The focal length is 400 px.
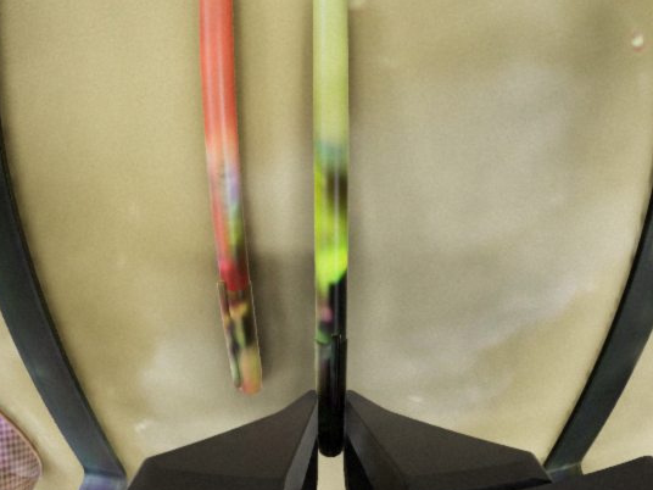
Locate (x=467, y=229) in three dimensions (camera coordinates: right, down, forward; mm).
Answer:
(41, -4, 111)

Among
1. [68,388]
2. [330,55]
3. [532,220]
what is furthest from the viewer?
[68,388]

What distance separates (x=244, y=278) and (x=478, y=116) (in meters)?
0.077

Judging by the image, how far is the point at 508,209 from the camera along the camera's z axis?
0.356ft

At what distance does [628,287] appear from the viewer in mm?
117

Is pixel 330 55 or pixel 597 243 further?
pixel 597 243

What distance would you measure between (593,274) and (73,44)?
17.9 cm

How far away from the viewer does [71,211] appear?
0.350ft

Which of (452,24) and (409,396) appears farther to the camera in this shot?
(409,396)

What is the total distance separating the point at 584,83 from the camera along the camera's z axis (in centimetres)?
9.3

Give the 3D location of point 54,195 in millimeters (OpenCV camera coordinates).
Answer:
(-85, -16, 104)

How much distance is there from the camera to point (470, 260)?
0.377ft

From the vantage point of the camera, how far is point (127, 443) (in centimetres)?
15.0

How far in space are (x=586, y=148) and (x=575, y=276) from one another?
0.143 feet

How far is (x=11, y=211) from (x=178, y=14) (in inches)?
3.19

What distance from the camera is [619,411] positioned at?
0.493 ft

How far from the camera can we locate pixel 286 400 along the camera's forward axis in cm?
13.6
